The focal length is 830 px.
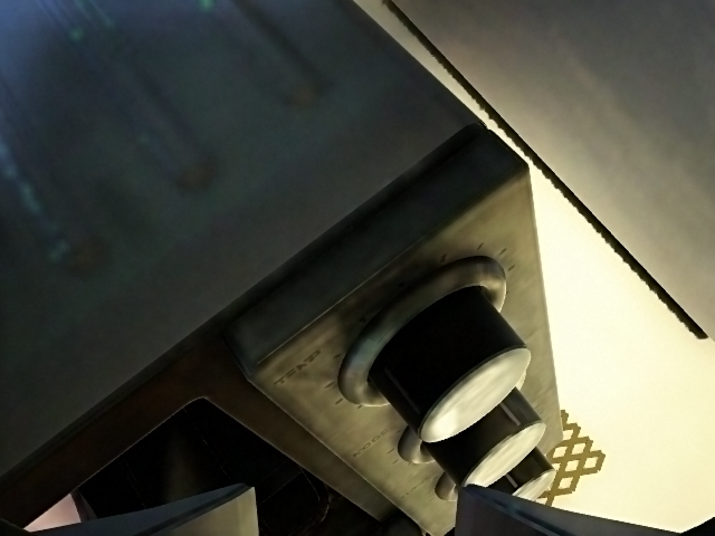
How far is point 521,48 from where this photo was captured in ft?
1.147

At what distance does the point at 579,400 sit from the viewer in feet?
1.266

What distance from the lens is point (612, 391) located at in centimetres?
38.4

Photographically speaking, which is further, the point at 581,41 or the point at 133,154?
the point at 581,41

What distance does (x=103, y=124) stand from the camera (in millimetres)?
185

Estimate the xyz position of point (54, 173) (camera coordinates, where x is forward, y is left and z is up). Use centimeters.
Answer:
(18.2, 6.6, 2.1)

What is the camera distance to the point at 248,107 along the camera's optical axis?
0.177 metres

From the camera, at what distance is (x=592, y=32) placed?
0.283m

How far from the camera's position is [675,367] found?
0.381m

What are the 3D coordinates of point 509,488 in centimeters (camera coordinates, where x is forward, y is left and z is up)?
(26.9, -4.9, -7.1)

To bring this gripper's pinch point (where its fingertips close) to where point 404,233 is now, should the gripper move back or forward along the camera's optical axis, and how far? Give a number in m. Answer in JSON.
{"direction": "forward", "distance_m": 0.030}

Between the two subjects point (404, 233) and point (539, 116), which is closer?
point (404, 233)

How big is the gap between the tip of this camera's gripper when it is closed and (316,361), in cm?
4.2

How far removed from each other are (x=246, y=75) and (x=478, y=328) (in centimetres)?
7.4

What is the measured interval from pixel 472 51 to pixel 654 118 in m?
0.148

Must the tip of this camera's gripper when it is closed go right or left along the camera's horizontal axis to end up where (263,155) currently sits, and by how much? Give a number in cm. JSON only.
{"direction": "left", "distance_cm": 1.9}

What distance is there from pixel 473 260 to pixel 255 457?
206mm

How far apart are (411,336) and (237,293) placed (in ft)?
0.121

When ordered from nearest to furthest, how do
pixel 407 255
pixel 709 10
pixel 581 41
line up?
pixel 407 255
pixel 709 10
pixel 581 41

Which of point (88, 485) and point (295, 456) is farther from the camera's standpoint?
point (88, 485)

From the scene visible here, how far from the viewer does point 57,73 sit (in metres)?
0.196

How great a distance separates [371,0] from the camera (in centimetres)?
52.4

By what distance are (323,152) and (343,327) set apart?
3.5 cm

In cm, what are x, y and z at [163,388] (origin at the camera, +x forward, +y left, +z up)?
(16.1, 3.8, -2.3)

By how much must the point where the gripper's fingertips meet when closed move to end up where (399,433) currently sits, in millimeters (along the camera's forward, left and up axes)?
(96, -11, -8)

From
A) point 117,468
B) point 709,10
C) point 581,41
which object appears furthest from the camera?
point 117,468

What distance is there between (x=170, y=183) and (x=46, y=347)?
0.135 feet
